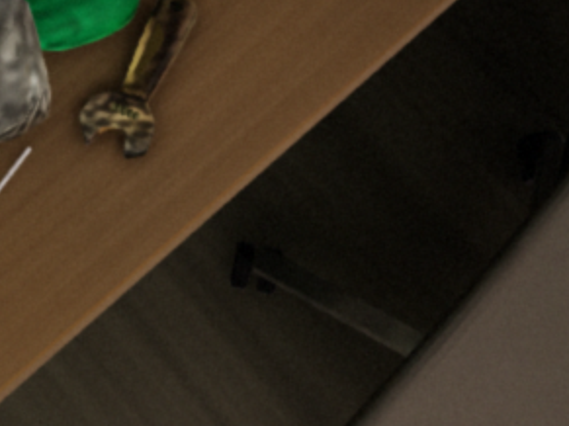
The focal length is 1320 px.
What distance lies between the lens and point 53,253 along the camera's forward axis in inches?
33.76

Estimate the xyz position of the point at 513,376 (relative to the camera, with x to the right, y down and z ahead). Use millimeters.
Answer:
(173, 124, 1029)

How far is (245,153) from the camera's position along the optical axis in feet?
2.906

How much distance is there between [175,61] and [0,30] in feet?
0.499

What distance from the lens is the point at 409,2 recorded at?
3.029 feet

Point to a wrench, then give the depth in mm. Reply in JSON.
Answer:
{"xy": [126, 118], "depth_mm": 873}

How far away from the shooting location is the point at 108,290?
854mm

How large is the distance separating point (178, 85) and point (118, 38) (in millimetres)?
54

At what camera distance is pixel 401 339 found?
57.80 inches

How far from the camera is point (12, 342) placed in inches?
33.07

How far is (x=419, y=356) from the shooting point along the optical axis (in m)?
1.037

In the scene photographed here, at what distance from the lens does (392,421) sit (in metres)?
1.018

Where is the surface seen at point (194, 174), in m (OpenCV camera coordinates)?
(-0.060, -0.025, 0.879)
